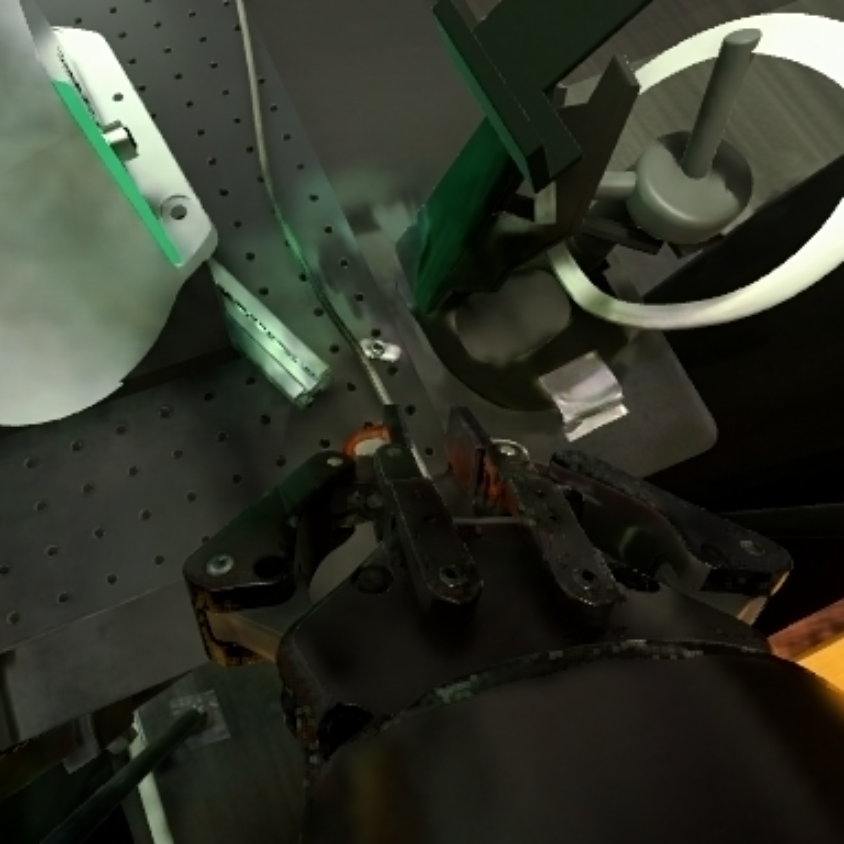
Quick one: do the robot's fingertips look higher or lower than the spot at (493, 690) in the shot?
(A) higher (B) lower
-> A
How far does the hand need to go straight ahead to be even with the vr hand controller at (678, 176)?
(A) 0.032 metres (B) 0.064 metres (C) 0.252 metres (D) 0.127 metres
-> A
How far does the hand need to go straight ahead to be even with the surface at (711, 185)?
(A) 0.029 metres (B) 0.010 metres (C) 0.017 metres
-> A
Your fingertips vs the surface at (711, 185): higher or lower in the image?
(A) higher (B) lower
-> B
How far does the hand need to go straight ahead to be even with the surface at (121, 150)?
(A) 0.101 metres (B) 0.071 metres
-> B
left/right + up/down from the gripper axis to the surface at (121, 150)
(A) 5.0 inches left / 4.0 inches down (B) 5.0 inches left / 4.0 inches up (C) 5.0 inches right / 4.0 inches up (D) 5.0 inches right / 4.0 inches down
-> B
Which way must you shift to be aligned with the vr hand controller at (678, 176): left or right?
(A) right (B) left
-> A
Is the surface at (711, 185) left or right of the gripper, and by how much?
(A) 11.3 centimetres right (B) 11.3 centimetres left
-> A
